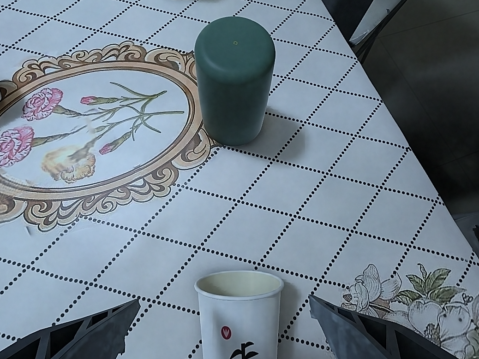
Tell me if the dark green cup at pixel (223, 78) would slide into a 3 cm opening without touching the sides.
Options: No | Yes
No
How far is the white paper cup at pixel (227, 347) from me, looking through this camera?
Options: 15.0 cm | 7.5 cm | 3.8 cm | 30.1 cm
15.0 cm
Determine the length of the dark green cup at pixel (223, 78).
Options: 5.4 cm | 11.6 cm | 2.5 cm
11.6 cm
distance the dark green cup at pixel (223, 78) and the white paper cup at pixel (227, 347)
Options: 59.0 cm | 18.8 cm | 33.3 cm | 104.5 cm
18.8 cm
